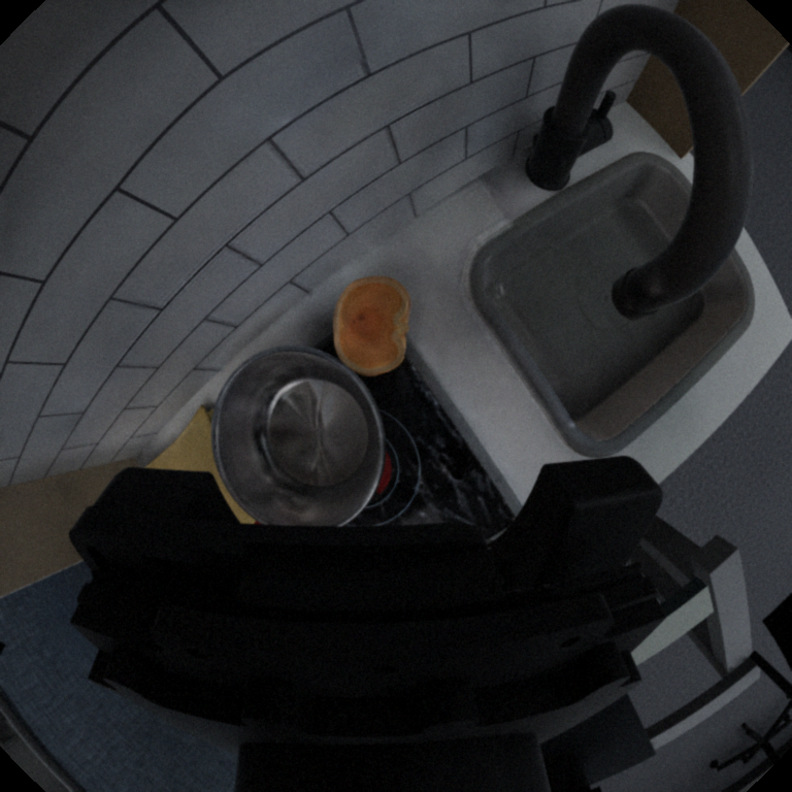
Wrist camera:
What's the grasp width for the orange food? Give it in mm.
48
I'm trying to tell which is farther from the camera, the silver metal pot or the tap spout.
silver metal pot
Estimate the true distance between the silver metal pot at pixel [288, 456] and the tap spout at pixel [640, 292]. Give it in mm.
251
